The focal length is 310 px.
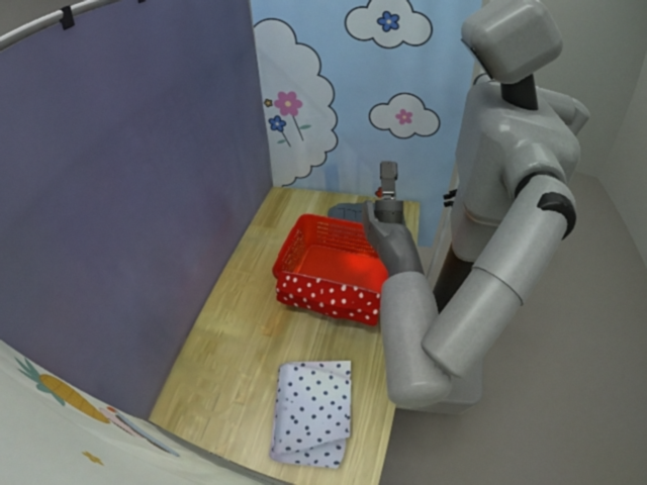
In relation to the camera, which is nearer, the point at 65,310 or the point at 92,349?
the point at 65,310

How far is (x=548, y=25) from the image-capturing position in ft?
0.942

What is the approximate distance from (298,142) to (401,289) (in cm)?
81.4

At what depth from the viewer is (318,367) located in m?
0.734

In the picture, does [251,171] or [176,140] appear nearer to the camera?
[176,140]

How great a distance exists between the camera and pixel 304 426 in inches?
24.59

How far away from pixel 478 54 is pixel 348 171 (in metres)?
0.777

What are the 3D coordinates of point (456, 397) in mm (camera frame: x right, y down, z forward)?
(541, 632, 1073)

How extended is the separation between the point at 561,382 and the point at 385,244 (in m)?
1.618

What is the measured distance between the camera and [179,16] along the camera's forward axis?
0.524 meters

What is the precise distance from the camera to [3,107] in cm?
23.7

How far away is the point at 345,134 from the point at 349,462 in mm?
979

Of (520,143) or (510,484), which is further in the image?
(510,484)

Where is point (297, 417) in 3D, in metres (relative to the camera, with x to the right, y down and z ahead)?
(-0.060, 0.407, 0.639)

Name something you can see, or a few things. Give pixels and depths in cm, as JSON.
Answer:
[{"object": "red polka dot skirt", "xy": [358, 301], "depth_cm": 74.5}, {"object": "white polka dot skirt", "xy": [316, 392], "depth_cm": 68.0}]

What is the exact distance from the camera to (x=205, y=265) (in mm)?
876

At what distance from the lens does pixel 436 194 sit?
1.124m

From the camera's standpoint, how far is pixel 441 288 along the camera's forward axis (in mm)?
862
